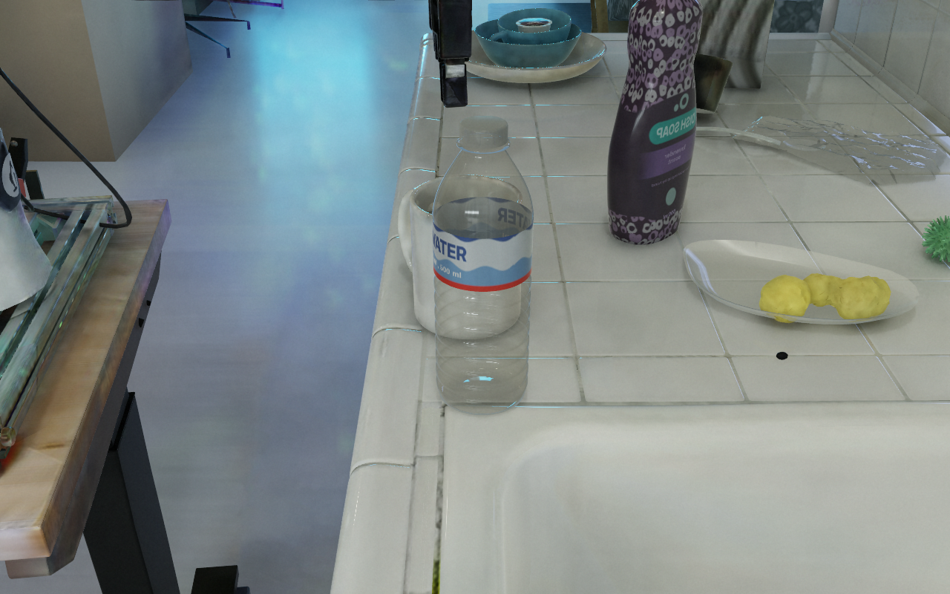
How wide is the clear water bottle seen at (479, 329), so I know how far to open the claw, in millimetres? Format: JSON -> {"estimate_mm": 61}
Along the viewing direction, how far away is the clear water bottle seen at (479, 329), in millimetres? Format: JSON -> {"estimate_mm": 588}
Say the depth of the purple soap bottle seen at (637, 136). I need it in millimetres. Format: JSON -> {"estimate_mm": 783}
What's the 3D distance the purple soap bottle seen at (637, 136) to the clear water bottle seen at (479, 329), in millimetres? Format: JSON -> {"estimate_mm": 283}
